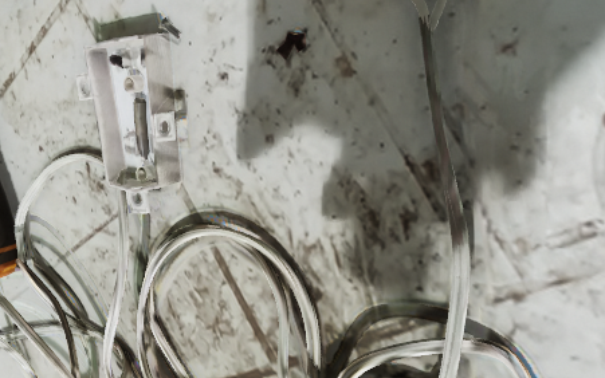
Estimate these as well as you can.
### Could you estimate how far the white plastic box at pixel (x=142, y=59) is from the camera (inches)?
11.8in.

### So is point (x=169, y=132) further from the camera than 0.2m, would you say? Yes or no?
Yes.

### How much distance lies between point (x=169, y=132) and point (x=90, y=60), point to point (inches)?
2.4in.

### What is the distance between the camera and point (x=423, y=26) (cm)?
21.8cm.

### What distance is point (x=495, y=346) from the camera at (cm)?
24.3cm.

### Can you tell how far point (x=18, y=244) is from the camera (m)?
0.386m.

